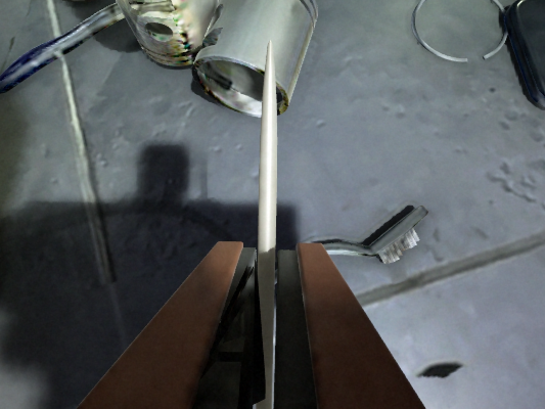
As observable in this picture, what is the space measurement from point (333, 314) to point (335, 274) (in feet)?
0.04

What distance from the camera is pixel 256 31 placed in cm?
18.4

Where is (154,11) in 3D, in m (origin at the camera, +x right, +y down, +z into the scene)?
(-0.062, -0.102, 0.196)

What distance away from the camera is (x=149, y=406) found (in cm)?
2.4

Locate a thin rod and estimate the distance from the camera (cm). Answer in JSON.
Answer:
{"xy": [266, 210], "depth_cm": 6.0}

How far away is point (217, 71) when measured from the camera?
226mm

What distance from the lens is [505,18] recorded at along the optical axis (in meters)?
0.24

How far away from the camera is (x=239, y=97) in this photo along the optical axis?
234 millimetres

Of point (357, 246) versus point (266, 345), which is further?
point (357, 246)

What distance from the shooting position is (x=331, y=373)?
0.03m

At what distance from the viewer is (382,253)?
7.97 inches

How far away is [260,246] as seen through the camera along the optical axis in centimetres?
6.2

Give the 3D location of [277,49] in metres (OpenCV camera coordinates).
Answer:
(0.003, -0.079, 0.187)

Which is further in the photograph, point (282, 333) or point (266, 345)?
point (266, 345)

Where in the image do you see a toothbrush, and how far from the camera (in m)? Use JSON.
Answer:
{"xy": [34, 64], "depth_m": 0.237}

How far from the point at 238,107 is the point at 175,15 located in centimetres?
6.2

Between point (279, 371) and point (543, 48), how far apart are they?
0.28 meters

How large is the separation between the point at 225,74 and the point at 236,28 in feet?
0.16

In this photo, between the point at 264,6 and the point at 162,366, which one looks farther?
the point at 264,6
